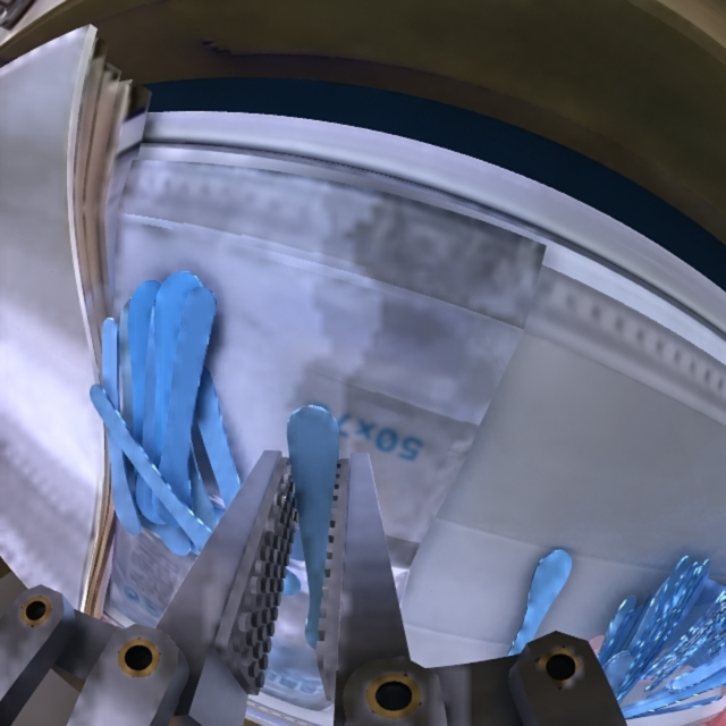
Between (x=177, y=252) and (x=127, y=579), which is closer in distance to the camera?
(x=177, y=252)

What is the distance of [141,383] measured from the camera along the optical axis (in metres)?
0.13

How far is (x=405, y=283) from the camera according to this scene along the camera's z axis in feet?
0.34

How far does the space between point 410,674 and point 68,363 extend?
211 mm

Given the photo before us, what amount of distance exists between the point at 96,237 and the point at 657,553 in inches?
13.11

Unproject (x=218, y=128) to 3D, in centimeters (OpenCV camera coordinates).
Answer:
(-5.5, -8.9, 10.7)

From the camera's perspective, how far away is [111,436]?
0.457ft

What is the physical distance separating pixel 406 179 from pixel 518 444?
10.2cm

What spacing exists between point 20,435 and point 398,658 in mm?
304

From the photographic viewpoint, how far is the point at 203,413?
13.8cm

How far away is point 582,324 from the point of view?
9.8cm

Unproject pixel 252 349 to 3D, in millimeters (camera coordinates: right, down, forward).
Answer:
(-41, -5, 128)

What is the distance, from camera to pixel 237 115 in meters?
0.10

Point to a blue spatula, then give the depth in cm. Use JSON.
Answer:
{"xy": [119, 491], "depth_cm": 14.8}

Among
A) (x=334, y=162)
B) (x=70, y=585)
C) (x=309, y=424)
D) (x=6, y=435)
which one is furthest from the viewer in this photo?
(x=6, y=435)

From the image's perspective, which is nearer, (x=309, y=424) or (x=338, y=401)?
(x=309, y=424)

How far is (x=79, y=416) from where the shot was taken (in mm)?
163

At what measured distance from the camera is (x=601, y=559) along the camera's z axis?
148 millimetres
